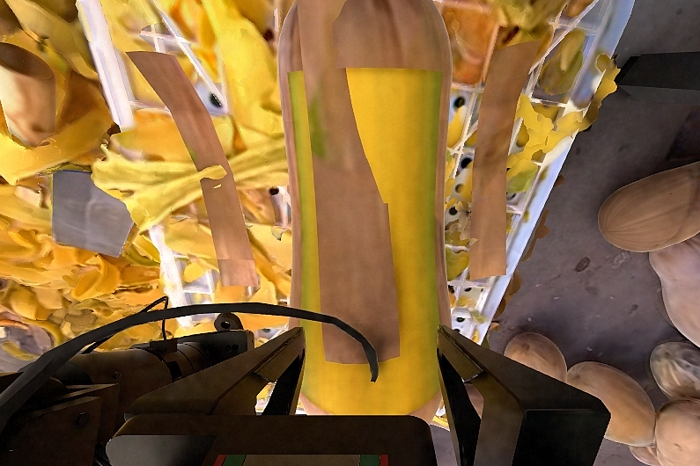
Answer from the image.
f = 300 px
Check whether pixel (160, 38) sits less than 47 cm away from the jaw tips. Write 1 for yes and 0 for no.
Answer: 1
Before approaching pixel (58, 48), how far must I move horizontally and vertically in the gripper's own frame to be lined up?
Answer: 23.6 cm left, 15.9 cm up
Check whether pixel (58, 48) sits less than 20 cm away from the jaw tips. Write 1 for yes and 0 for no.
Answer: 0
